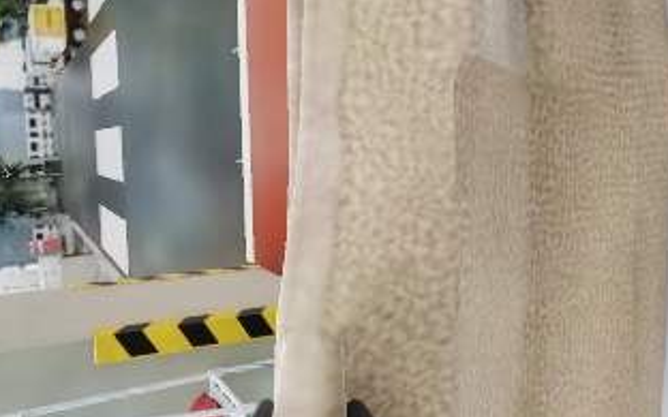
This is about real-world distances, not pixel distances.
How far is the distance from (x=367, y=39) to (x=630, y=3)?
106mm

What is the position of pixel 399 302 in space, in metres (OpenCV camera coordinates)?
(0.010, 0.014, 0.099)

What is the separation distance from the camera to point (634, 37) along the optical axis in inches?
6.93

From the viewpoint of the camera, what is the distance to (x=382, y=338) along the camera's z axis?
97mm

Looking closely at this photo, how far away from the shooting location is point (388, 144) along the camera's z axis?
0.104m

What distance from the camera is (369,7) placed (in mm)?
104

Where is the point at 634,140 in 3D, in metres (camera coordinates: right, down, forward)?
(0.078, -0.018, 0.175)

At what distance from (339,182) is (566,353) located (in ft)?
0.307

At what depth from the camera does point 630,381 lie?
18.2 cm

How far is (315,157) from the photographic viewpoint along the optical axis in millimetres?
102

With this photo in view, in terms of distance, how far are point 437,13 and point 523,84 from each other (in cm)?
4.6

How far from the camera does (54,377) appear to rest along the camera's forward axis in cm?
180.0

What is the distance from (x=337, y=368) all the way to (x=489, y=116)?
0.061 metres

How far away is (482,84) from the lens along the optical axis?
0.388 feet

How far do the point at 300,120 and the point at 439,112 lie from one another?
0.023 meters

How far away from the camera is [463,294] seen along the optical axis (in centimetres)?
11.0

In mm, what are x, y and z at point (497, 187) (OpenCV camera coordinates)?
(31, -4, 128)
